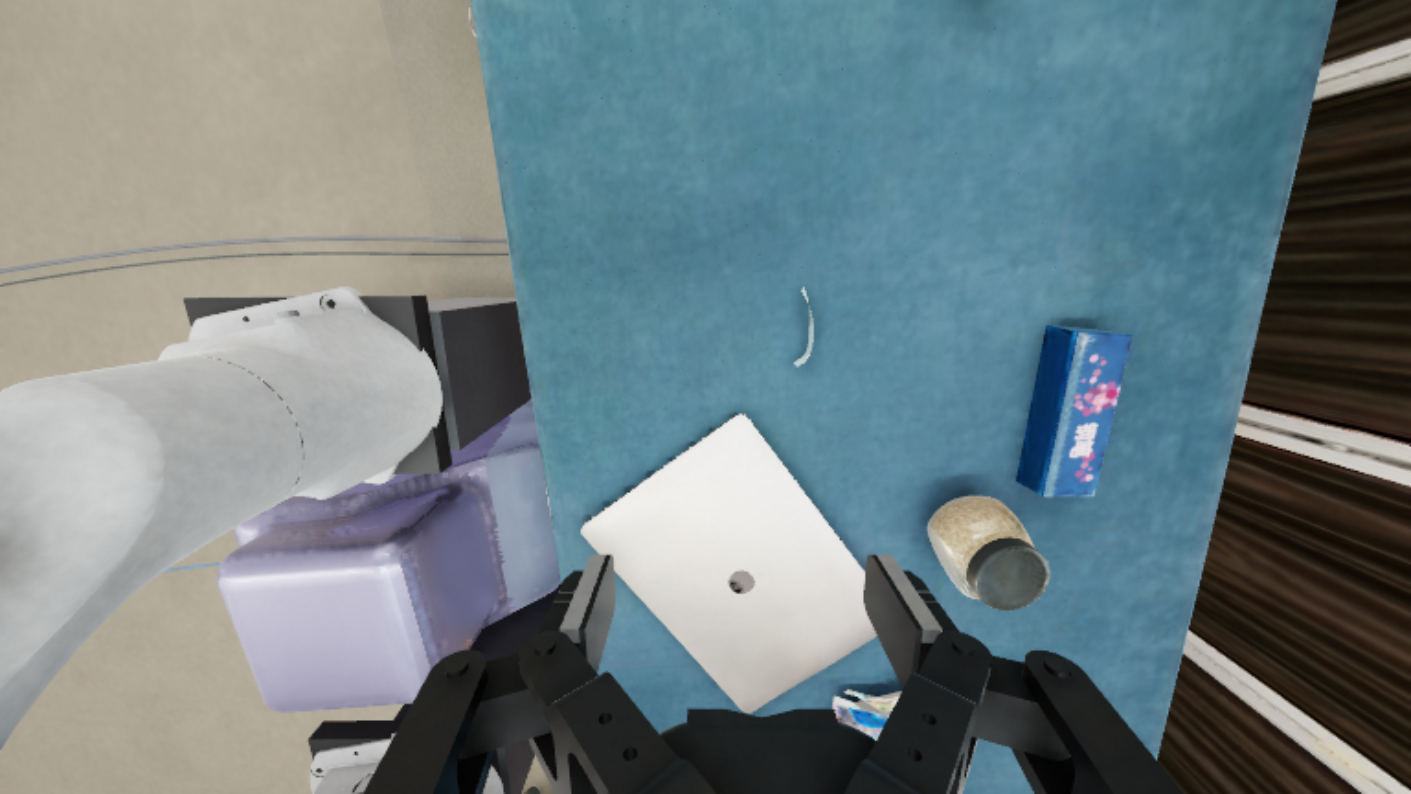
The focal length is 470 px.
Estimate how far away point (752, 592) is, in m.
0.502
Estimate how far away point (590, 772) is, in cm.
8.1
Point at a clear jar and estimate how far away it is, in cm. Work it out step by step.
Position in the image: (963, 522)
Edges: (944, 567), (1006, 505)
Apparent size = √((1006 − 944)² + (567 − 505)²) = 88 px
Real size ≈ 8.6 cm
Depth = focal length × real size ÷ apparent size = 470 × 8.6 ÷ 88 = 45.9 cm
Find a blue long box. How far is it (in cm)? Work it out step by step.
Position in the image: (1068, 353)
Edges: (1056, 496), (1089, 329)
Apparent size = √((1089 − 1056)² + (496 − 329)²) = 170 px
Real size ≈ 16.1 cm
Depth = focal length × real size ÷ apparent size = 470 × 16.1 ÷ 170 = 44.5 cm
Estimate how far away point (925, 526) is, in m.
0.499
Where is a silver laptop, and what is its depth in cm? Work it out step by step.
Position in the image: (785, 561)
Edges: (666, 627), (819, 512)
Apparent size = √((819 − 666)² + (627 − 512)²) = 191 px
Real size ≈ 21.1 cm
Depth = focal length × real size ÷ apparent size = 470 × 21.1 ÷ 191 = 51.9 cm
